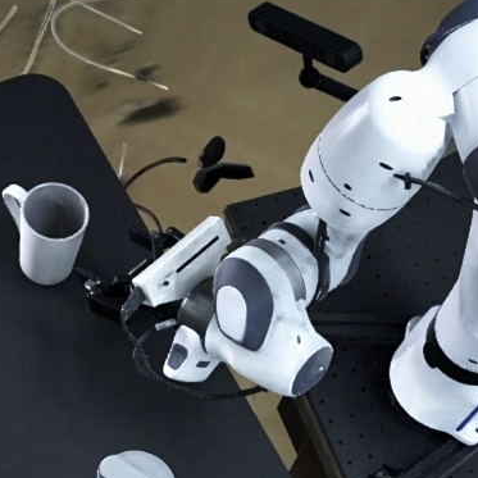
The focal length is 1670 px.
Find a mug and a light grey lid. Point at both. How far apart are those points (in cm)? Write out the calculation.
Mug: pixel (51, 246), depth ≈ 206.2 cm
Light grey lid: pixel (126, 476), depth ≈ 181.2 cm
Offset in the image plane ≈ 29.6 cm
Depth offset = 206.2 - 181.2 = 25.0 cm
Straight-line distance = sqrt(offset in the image plane^2 + depth offset^2) = sqrt(29.6^2 + 25.0^2) = 38.7 cm
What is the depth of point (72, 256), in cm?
211.4
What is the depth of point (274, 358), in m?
1.860
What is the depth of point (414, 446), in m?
2.162
